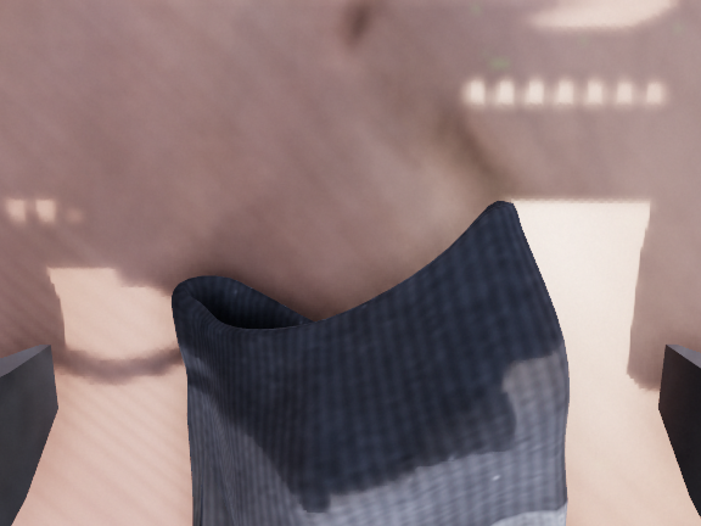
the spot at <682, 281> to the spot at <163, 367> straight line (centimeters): 8.0
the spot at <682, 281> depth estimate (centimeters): 13.0
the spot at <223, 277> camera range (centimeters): 13.0
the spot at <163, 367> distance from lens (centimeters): 13.7
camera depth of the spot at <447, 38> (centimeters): 11.9
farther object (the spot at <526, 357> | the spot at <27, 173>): spot at <27, 173>
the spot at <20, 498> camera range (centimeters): 11.4
